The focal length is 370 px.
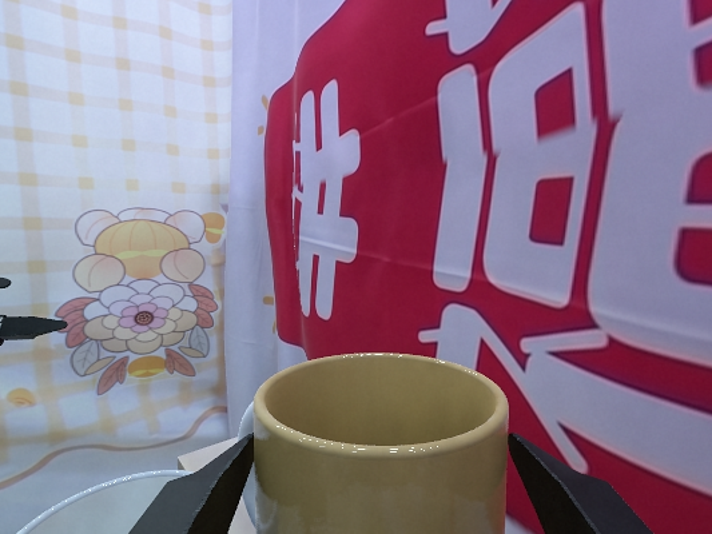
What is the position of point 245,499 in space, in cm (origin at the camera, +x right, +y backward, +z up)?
(-5.0, -17.1, -10.7)

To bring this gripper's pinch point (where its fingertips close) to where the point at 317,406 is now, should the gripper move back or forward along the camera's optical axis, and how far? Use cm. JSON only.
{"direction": "forward", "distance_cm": 2.4}

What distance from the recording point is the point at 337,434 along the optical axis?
16.7 cm

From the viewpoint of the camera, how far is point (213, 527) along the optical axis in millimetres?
95

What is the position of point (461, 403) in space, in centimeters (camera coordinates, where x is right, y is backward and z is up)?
(4.3, -15.0, -5.7)

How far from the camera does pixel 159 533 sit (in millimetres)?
82

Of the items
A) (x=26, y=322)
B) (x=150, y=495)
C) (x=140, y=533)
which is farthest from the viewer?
(x=26, y=322)

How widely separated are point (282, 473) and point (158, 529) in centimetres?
2.9

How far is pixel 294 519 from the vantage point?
98 millimetres

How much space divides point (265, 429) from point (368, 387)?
0.239 feet

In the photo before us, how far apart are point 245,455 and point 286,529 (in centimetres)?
2.8

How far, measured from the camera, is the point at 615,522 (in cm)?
8.1

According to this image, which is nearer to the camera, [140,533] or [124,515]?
[140,533]

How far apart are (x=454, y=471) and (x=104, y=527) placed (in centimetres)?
18.5

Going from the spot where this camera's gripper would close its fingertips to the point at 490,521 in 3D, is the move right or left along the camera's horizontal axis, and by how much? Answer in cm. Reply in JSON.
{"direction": "right", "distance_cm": 2.7}

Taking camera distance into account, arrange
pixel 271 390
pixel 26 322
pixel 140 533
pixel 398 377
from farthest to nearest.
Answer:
pixel 26 322 → pixel 398 377 → pixel 271 390 → pixel 140 533

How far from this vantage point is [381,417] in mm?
171

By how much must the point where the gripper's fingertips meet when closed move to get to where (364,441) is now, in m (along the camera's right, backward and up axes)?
(-0.006, -0.034, -0.020)

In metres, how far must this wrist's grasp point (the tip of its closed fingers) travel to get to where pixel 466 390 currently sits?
0.037

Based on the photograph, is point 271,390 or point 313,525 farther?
point 271,390

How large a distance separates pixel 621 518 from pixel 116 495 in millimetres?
210

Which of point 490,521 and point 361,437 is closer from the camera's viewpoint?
point 490,521

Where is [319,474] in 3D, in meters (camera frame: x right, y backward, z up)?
(-0.009, -0.093, -0.052)

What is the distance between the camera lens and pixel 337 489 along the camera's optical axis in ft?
0.300

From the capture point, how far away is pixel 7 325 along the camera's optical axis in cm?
39.5

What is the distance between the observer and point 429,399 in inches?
6.40

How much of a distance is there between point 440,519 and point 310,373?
80mm
